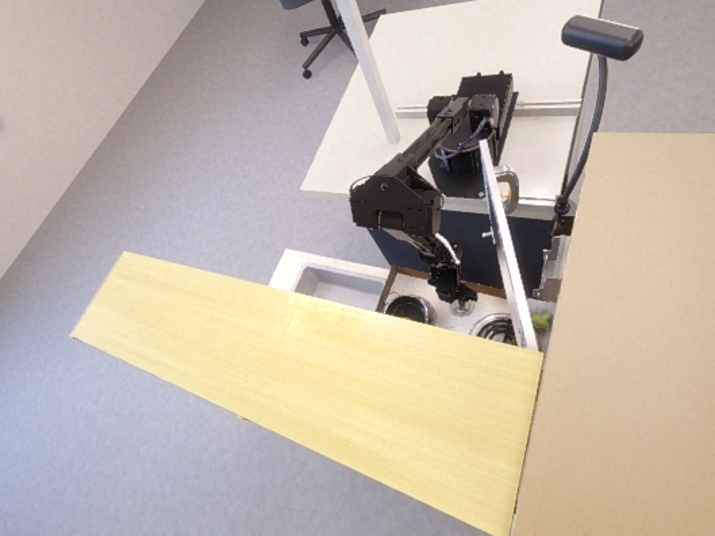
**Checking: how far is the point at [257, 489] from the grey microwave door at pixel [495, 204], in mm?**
roughly 1404 millimeters

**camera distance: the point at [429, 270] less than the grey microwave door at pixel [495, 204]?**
no

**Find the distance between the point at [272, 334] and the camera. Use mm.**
roughly 490 millimeters

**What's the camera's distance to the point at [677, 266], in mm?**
roughly 328 millimeters

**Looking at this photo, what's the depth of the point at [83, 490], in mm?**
roughly 1665 millimeters

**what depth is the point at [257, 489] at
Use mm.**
roughly 1424 millimeters

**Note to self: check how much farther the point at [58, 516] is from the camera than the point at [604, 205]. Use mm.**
roughly 1275 millimeters

